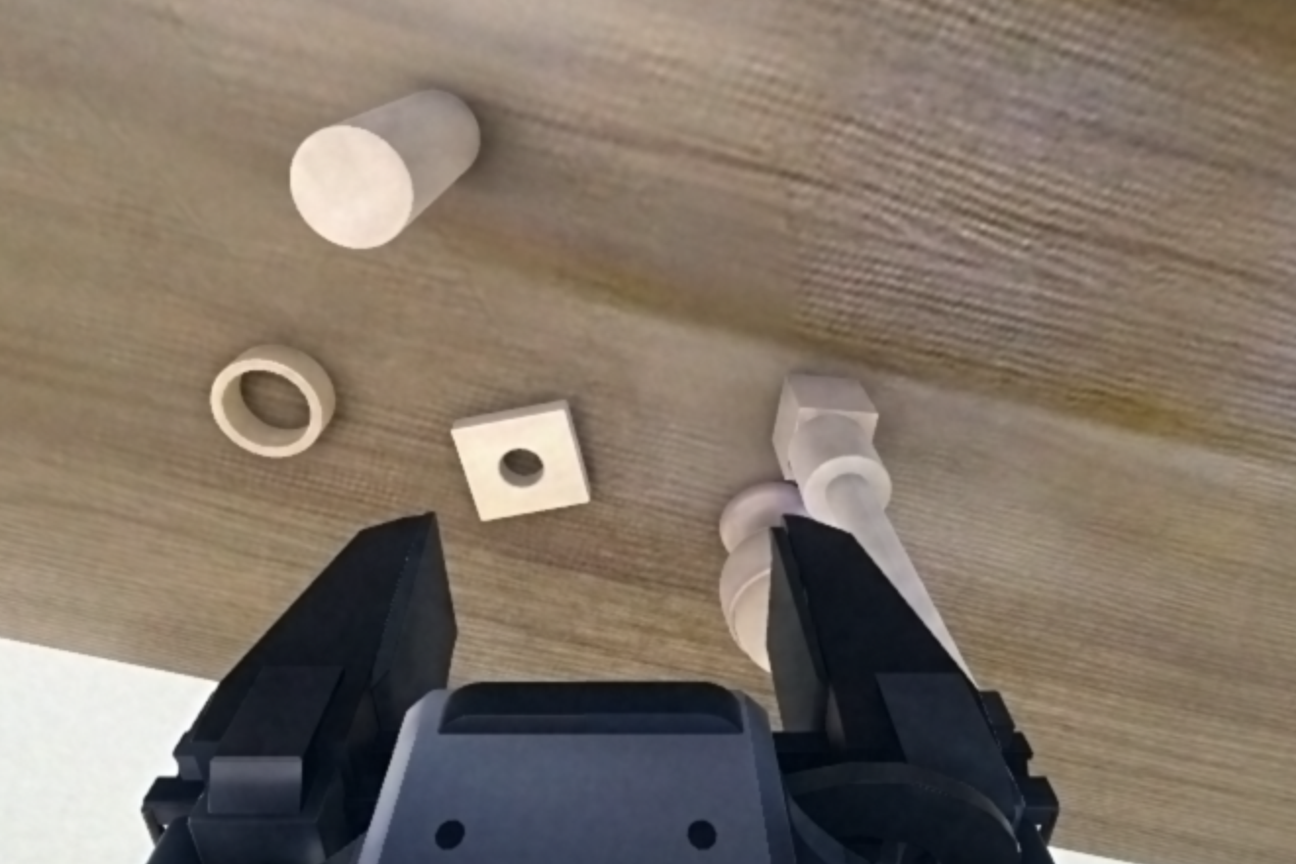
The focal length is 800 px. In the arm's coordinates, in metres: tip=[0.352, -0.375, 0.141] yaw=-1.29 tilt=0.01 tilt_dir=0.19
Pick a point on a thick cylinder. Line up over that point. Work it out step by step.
Thick cylinder: pixel (377, 167)
Where the gripper would land: (623, 265)
Offset right in the picture ≈ -0.055 m
Offset up in the picture ≈ 0.050 m
Picture right, in the arm's axes = (cos(yaw), sin(yaw)) = (cos(-1.29), sin(-1.29)) = (0.277, -0.961)
Picture up, in the arm's axes = (-sin(yaw), cos(yaw)) = (0.961, 0.277)
Move = offset right × picture right + offset up × picture up = -0.055 × (0.277, -0.961) + 0.050 × (0.961, 0.277) = (0.033, 0.067) m
New position = tip + move = (0.352, -0.375) + (0.033, 0.067) = (0.385, -0.308) m
Length of the move = √(0.033² + 0.067²) = 0.075 m
Lined up already (within 0.02 m)? 0.075 ≥ 0.02, so no
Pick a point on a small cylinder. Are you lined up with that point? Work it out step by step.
Small cylinder: pixel (812, 461)
Where the gripper would land: (623, 265)
Offset right in the picture ≈ 0.063 m
Offset up in the picture ≈ -0.050 m
Picture right, in the arm's axes = (cos(yaw), sin(yaw)) = (cos(-1.29), sin(-1.29)) = (0.277, -0.961)
Picture up, in the arm's axes = (-sin(yaw), cos(yaw)) = (0.961, 0.277)
Move = offset right × picture right + offset up × picture up = 0.063 × (0.277, -0.961) + (-0.050) × (0.961, 0.277) = (-0.031, -0.074) m
New position = tip + move = (0.352, -0.375) + (-0.031, -0.074) = (0.321, -0.449) m
Length of the move = √((-0.031)² + (-0.074)²) = 0.080 m
Lined up (within 0.02 m)? 0.080 ≥ 0.02, so no
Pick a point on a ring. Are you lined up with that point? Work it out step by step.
Ring: pixel (255, 439)
Where the gripper would land: (623, 265)
Offset right in the picture ≈ -0.140 m
Offset up in the picture ≈ -0.065 m
Picture right, in the arm's axes = (cos(yaw), sin(yaw)) = (cos(-1.29), sin(-1.29)) = (0.277, -0.961)
Picture up, in the arm's axes = (-sin(yaw), cos(yaw)) = (0.961, 0.277)
Move = offset right × picture right + offset up × picture up = -0.140 × (0.277, -0.961) + (-0.065) × (0.961, 0.277) = (-0.101, 0.117) m
New position = tip + move = (0.352, -0.375) + (-0.101, 0.117) = (0.251, -0.258) m
Length of the move = √((-0.101)² + 0.117²) = 0.155 m
Lined up (within 0.02 m)? 0.155 ≥ 0.02, so no
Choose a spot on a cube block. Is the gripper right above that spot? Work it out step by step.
Cube block: pixel (849, 400)
Where the gripper would land: (623, 265)
Offset right in the picture ≈ 0.082 m
Offset up in the picture ≈ -0.044 m
Picture right, in the arm's axes = (cos(yaw), sin(yaw)) = (cos(-1.29), sin(-1.29)) = (0.277, -0.961)
Picture up, in the arm's axes = (-sin(yaw), cos(yaw)) = (0.961, 0.277)
Move = offset right × picture right + offset up × picture up = 0.082 × (0.277, -0.961) + (-0.044) × (0.961, 0.277) = (-0.020, -0.091) m
New position = tip + move = (0.352, -0.375) + (-0.020, -0.091) = (0.332, -0.466) m
Length of the move = √((-0.020)² + (-0.091)²) = 0.093 m
Lined up (within 0.02 m)? 0.093 ≥ 0.02, so no
